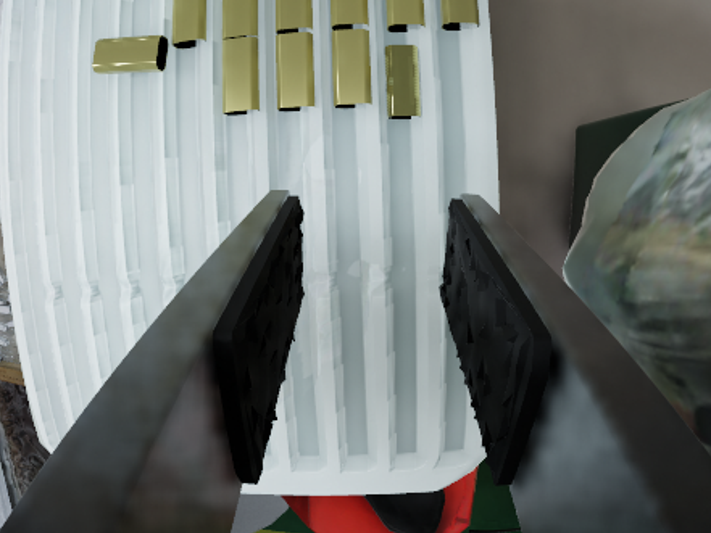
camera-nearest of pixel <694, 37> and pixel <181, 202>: pixel <181, 202>
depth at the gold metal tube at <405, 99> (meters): 0.224
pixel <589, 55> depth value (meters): 0.444
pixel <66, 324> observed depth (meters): 0.257
